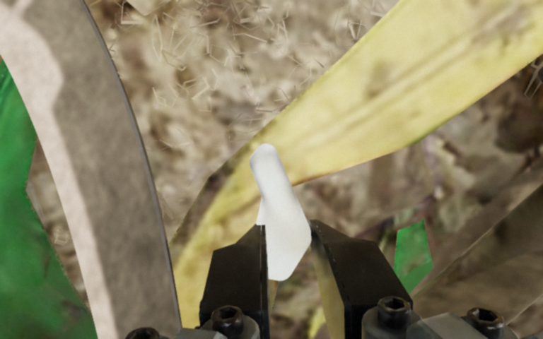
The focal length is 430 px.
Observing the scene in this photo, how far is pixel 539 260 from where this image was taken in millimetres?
169

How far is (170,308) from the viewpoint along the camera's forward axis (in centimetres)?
19.1

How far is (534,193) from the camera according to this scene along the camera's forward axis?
0.602 feet

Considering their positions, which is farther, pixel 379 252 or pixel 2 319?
pixel 2 319

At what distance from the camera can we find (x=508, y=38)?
185 millimetres

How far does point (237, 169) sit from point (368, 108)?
0.064 meters

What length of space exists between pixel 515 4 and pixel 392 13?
5.3 centimetres

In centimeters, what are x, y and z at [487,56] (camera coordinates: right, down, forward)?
(9.4, -4.9, 18.6)

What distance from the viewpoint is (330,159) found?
0.191 metres

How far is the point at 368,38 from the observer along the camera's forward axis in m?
0.184

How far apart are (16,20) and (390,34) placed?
0.512ft

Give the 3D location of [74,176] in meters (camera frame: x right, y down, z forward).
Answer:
(-0.084, 0.003, 0.182)

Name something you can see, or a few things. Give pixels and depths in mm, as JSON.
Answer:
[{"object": "white plastic fragment", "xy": [293, 239], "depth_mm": 128}]

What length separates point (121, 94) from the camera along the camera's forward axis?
0.180m

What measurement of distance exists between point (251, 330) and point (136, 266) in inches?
5.22

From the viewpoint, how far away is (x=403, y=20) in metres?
0.183

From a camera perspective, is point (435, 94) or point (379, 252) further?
point (435, 94)

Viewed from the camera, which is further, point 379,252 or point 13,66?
point 13,66
